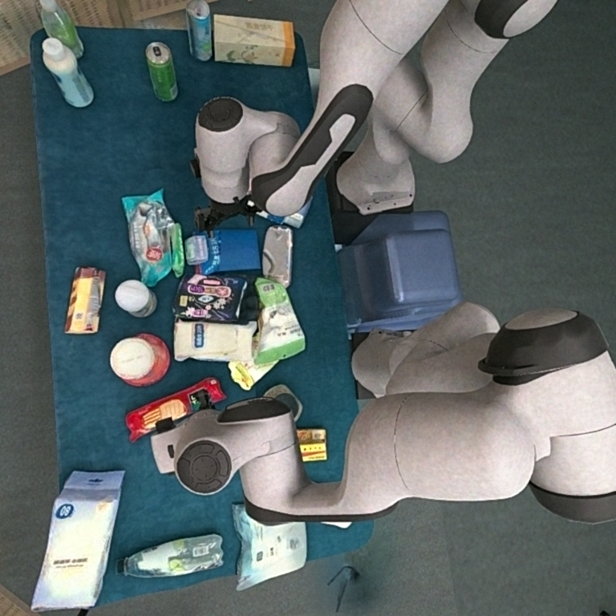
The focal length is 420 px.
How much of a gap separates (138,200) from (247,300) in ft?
1.177

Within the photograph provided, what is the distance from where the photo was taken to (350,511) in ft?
1.640

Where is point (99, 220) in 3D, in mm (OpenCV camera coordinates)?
(-508, -215, 1026)

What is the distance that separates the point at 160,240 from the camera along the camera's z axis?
100.7cm

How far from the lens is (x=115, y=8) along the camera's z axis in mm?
1775

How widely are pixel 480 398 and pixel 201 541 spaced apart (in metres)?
0.775

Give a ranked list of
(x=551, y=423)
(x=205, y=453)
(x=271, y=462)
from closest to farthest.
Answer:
(x=551, y=423), (x=205, y=453), (x=271, y=462)

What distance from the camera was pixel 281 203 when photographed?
67.6 centimetres

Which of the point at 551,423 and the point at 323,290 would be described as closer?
the point at 551,423

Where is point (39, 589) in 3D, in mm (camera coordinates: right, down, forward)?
(-518, 543, 811)

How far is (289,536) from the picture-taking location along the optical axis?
977mm

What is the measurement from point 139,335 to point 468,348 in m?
0.738

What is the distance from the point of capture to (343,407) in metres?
1.073

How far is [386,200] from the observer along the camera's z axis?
115.1 centimetres

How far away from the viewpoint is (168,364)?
999 millimetres

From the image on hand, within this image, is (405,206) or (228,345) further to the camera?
(405,206)

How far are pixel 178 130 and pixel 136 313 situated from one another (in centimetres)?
50.0
